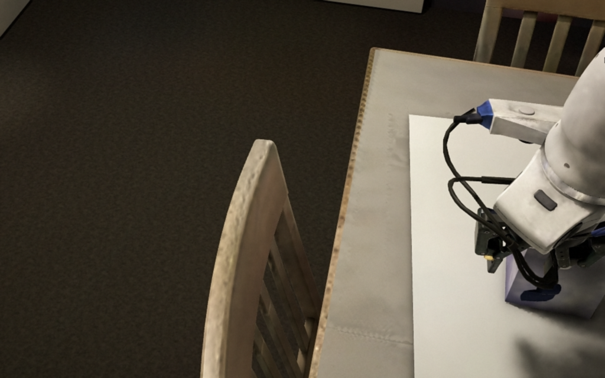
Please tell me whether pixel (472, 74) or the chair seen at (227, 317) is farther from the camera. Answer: pixel (472, 74)
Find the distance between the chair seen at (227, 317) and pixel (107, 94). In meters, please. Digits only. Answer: 1.78
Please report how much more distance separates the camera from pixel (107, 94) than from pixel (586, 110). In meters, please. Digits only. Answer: 1.81
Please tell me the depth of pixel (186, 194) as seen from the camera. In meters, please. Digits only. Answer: 2.08
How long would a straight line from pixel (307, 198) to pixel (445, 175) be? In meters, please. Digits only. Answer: 1.03
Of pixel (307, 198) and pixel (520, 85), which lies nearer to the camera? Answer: pixel (520, 85)
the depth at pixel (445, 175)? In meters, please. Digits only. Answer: 1.09
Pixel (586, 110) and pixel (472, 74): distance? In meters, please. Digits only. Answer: 0.73
